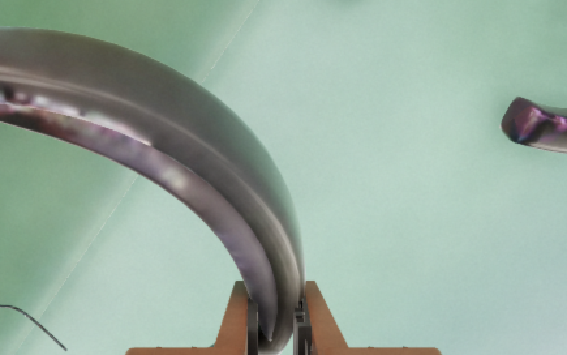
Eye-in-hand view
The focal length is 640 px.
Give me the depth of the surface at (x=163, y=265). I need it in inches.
12.0 in
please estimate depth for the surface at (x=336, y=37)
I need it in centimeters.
25.3 cm
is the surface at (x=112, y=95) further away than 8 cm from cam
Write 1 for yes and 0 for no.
1
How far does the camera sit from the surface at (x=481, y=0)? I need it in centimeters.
24.9 cm
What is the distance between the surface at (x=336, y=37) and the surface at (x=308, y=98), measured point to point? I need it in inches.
1.1 in
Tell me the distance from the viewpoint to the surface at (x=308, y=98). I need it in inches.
10.5 in
